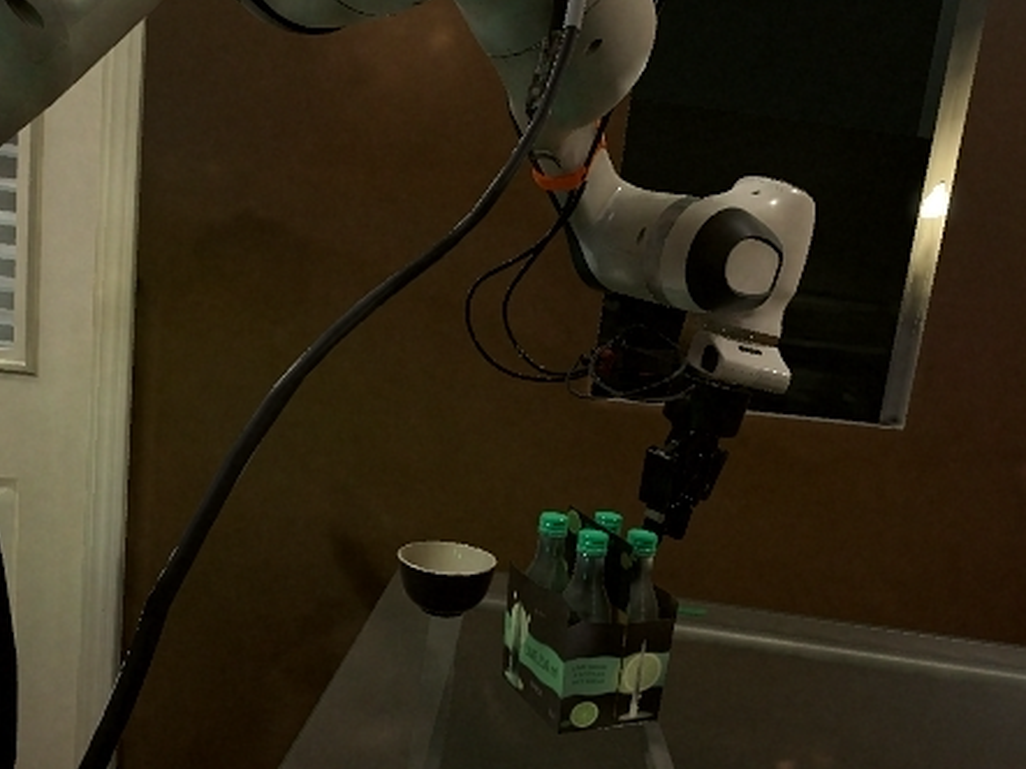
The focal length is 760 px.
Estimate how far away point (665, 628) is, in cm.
66.2
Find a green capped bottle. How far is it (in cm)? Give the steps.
Pixel: (580, 591)
Edge pixels: (582, 551), (588, 620)
Size in pixels = sqrt((588 - 582)^2 + (620 - 551)^2) = 69 px
True size ≈ 5.7 cm
Depth = focal length * true size / size in pixels = 760 * 5.7 / 69 = 62.8 cm
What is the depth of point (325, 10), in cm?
41.8
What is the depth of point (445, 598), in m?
0.830
